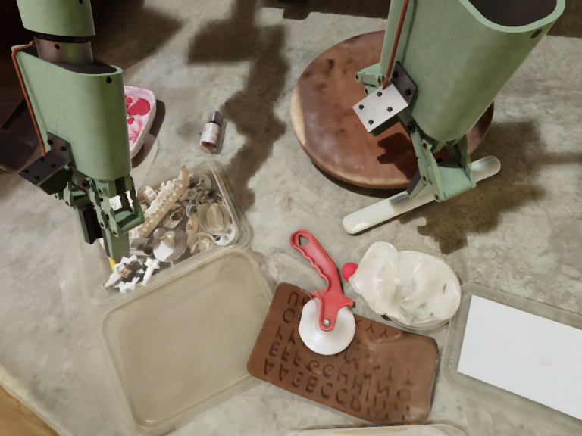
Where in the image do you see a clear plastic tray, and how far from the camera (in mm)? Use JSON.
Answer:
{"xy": [514, 406], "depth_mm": 340}

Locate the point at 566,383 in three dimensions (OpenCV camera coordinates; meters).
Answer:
(0.295, 0.178, 0.336)

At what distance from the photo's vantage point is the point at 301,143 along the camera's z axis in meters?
0.454

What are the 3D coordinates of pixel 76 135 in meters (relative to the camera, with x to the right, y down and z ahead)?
(-0.181, -0.070, 0.266)

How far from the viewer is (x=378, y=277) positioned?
1.177ft

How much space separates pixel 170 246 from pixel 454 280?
37.3cm

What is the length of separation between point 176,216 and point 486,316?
44.0 cm

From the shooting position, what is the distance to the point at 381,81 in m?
0.271

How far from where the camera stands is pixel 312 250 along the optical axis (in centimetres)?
43.1

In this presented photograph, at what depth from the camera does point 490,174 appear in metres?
0.425

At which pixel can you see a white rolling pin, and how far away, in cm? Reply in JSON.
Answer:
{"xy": [361, 216], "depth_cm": 42.0}

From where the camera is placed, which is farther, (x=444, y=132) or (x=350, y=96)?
(x=350, y=96)

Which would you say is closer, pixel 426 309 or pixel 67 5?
pixel 67 5

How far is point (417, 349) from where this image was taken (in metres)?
0.342

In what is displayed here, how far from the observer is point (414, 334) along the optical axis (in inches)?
13.48

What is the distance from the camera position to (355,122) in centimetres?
45.0

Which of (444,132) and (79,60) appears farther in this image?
(79,60)

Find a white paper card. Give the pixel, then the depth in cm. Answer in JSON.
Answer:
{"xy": [532, 365], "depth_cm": 34.7}

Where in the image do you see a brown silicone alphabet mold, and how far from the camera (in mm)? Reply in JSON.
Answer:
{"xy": [396, 390], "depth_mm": 350}

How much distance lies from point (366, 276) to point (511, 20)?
272mm

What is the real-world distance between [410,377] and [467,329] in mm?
90

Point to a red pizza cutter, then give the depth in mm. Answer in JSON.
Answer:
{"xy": [320, 335], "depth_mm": 384}
